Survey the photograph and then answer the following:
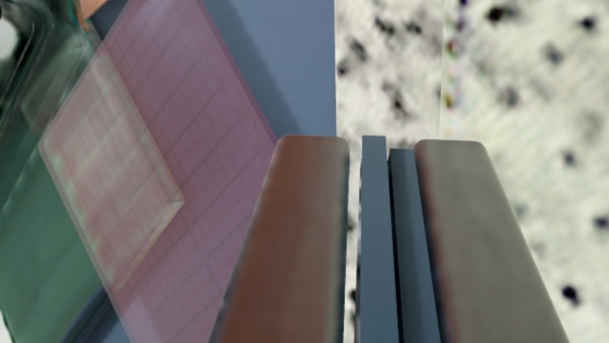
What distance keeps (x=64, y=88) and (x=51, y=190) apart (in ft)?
0.126

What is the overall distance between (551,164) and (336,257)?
4.8 centimetres

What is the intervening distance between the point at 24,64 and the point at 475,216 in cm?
28.8

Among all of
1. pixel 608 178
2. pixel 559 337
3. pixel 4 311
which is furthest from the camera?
pixel 4 311

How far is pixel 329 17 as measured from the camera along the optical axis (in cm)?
25.3

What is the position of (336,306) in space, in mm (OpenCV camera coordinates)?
(2, 8, 61)

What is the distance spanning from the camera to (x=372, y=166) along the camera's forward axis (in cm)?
8.4

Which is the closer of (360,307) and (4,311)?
(360,307)

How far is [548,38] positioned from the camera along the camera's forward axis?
0.350 ft

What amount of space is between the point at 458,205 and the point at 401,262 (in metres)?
0.010

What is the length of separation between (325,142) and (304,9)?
17.2 centimetres

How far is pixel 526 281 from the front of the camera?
0.065 metres

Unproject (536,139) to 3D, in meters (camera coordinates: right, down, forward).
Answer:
(0.023, -0.003, 0.110)

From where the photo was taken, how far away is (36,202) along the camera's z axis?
365 millimetres

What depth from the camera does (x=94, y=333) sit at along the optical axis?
36.6 centimetres

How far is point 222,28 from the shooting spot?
283mm

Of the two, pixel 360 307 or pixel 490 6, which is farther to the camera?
pixel 490 6

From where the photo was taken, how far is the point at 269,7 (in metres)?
0.268

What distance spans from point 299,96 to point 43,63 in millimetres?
98

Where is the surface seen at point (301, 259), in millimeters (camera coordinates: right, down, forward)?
(0, 5, 67)

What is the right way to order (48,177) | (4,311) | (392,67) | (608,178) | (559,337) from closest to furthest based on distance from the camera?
(559,337) → (608,178) → (392,67) → (48,177) → (4,311)

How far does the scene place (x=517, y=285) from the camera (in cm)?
6.4
